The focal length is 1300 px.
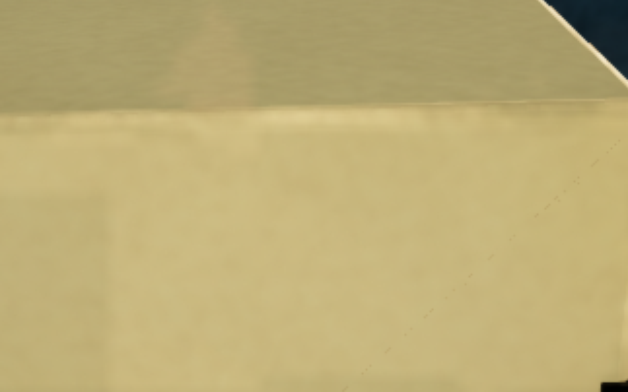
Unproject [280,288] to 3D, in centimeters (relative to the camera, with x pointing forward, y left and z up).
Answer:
(11.5, 0.3, -0.8)

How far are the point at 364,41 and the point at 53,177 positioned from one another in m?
0.037

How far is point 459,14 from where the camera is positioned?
0.467 ft

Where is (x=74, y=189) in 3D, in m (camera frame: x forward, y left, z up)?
(0.110, 0.021, 0.001)

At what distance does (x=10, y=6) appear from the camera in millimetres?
159

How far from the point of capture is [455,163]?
0.368 ft

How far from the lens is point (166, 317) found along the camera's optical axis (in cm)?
11.5

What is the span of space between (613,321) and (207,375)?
0.037 m

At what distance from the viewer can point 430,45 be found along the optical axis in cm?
13.0

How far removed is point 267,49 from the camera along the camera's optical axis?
12.9 centimetres

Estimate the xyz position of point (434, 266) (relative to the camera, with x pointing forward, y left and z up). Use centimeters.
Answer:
(11.5, -1.1, -0.6)

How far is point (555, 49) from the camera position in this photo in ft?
0.420

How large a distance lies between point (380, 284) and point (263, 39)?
0.102 ft

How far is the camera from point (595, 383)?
0.394 ft

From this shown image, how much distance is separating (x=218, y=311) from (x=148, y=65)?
2.5 centimetres

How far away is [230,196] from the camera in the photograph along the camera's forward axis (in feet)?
0.366

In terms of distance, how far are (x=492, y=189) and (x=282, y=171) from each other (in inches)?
0.72

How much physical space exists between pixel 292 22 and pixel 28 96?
36 millimetres
